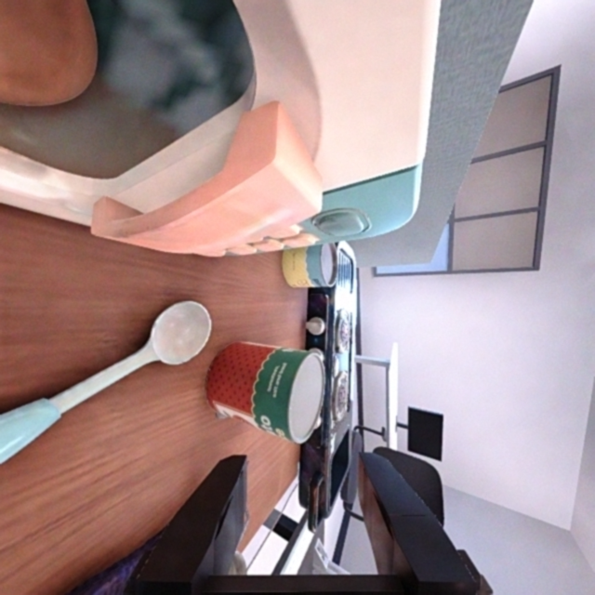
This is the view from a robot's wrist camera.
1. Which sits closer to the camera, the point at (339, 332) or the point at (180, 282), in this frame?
the point at (180, 282)
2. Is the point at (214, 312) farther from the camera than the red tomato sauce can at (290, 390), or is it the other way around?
the point at (214, 312)
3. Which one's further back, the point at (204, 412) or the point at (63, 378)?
the point at (204, 412)
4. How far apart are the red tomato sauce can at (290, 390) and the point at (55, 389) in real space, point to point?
4.7 in
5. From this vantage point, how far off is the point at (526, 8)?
3.9 in
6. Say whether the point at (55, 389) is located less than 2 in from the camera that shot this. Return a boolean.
false
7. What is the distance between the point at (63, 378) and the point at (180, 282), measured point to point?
3.1 in
